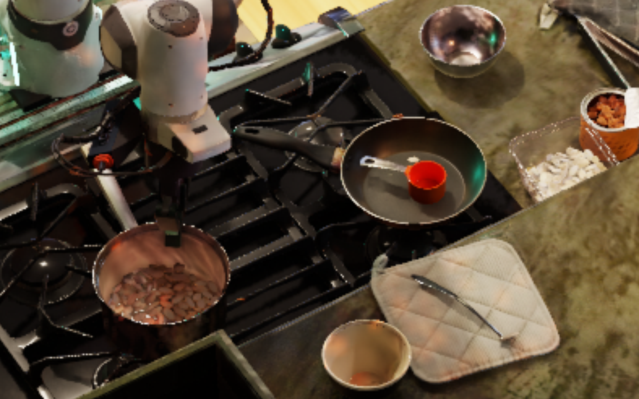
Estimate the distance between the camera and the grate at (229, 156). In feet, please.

16.3 feet

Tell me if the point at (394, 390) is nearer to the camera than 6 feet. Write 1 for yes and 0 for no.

0

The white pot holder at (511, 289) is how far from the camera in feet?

15.1 feet

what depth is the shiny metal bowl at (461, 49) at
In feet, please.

16.8 feet

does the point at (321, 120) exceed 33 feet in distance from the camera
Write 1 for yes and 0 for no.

0

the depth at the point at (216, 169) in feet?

16.1 feet

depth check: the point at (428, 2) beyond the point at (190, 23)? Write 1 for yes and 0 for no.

1

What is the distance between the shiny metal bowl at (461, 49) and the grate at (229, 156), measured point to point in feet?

1.3 feet

